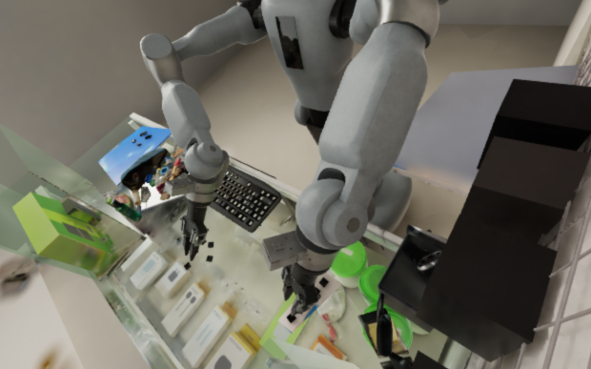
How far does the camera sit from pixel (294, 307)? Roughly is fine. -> 50 centimeters
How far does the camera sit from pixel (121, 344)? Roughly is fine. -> 174 centimeters
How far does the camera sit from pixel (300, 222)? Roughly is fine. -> 35 centimeters
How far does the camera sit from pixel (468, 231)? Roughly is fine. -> 29 centimeters
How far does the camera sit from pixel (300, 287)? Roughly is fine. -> 46 centimeters
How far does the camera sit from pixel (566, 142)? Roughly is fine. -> 33 centimeters
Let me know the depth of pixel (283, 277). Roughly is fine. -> 53 centimeters
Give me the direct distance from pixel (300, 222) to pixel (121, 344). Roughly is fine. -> 206 centimeters
